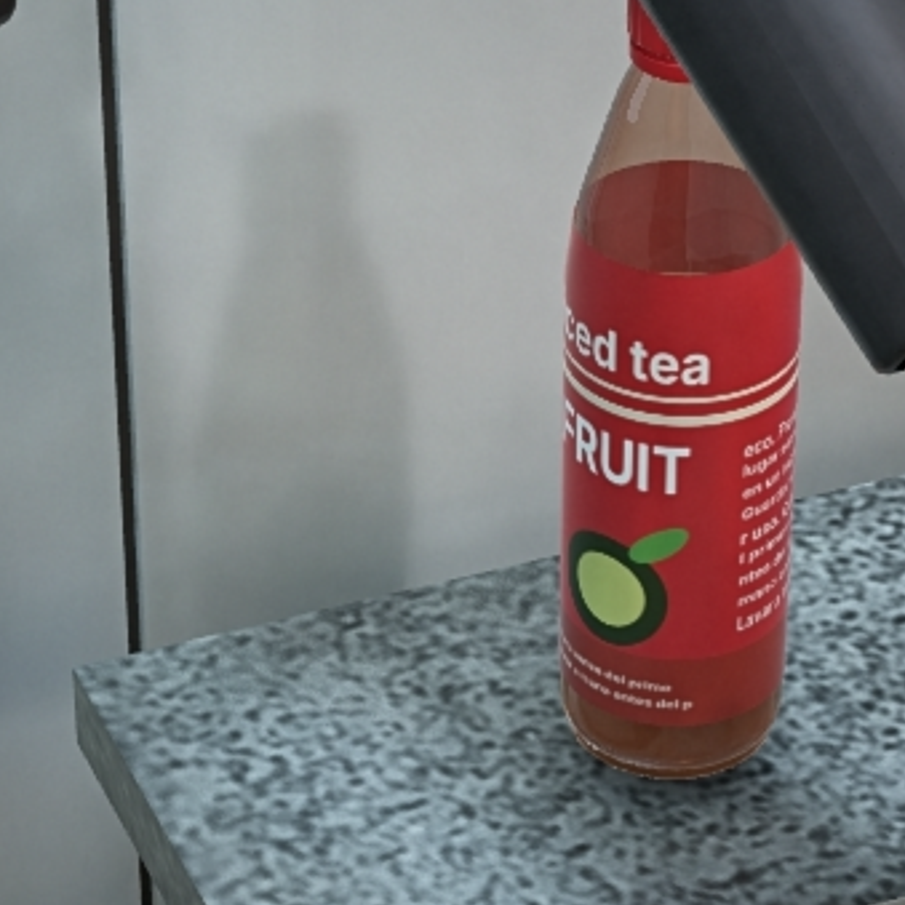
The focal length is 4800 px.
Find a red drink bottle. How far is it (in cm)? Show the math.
Location: (639, 305)
Edges: (563, 420), (795, 424)
Size in the image = sqrt((795 - 563)^2 + (424 - 420)^2) = 232 px
Physical size ≈ 6.0 cm
Distance = focal length * physical size / size in the image = 4800 * 6.0 / 232 = 124.1 cm
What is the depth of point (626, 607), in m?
1.264
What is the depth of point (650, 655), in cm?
127.0
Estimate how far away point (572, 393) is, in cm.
124.5
